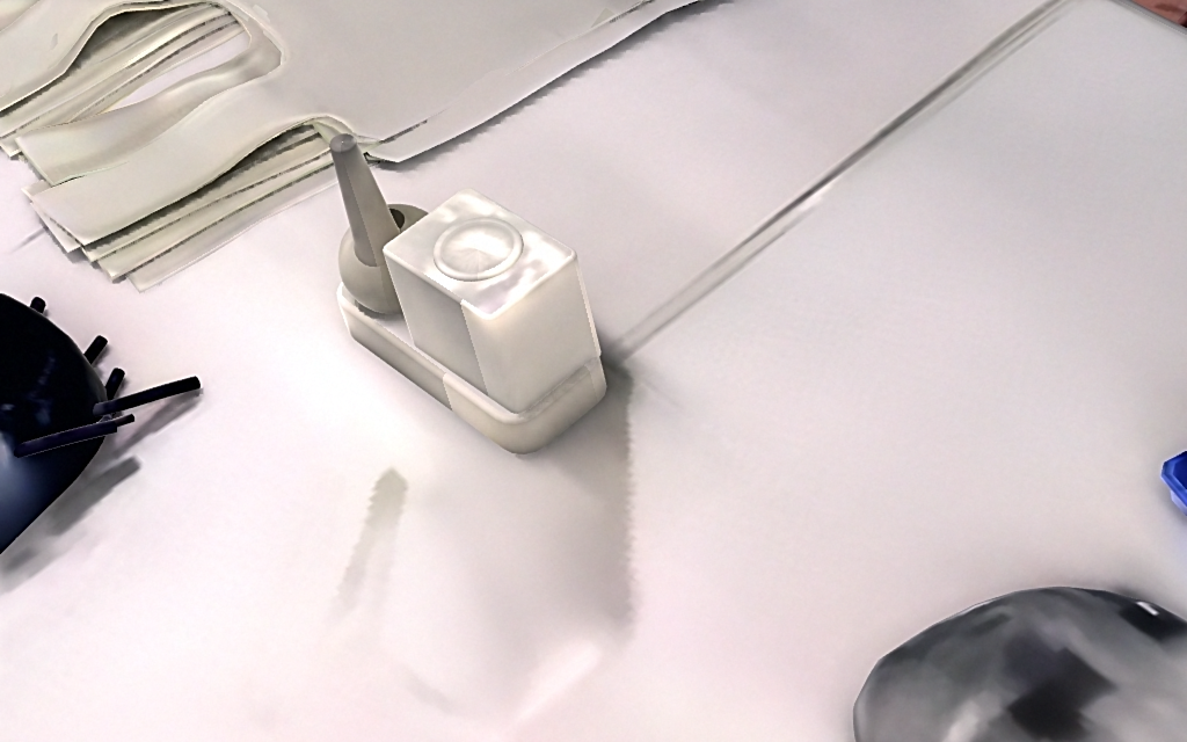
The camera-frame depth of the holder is 6 feet.
